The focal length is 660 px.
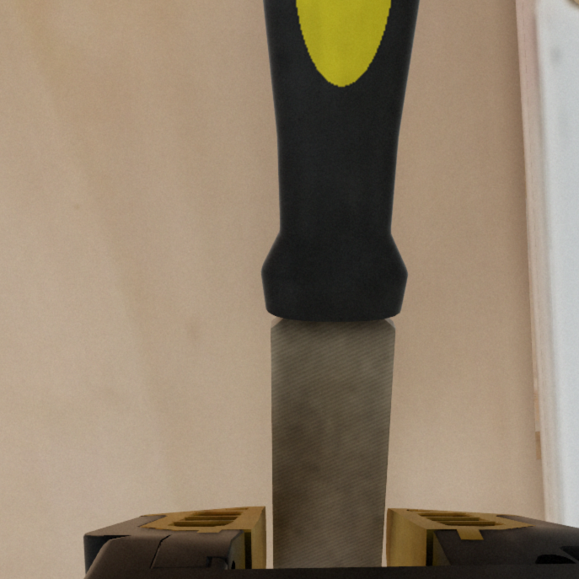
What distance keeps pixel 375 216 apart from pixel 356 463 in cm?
5.8

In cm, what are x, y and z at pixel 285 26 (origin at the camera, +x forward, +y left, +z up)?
(11.3, 0.1, 4.5)

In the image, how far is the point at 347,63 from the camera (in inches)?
4.46

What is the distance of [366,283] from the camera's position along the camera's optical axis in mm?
126

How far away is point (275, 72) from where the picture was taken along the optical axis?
0.118 m

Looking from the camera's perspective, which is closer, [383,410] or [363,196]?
[363,196]

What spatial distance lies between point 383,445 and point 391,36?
0.277ft

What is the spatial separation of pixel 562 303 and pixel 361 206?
0.096 meters

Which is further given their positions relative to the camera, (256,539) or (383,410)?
(383,410)

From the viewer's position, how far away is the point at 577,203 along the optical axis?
181mm

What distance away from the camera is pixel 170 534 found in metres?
0.102

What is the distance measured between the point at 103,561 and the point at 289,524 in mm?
71

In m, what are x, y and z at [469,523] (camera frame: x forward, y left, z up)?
(0.121, -0.033, -0.043)

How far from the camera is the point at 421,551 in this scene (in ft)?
0.359

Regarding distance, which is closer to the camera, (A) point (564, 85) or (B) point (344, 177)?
(B) point (344, 177)

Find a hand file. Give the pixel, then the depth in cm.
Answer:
[349, 294], 12.6 cm

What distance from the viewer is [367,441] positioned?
0.146m

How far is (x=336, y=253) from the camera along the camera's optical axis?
0.410 feet
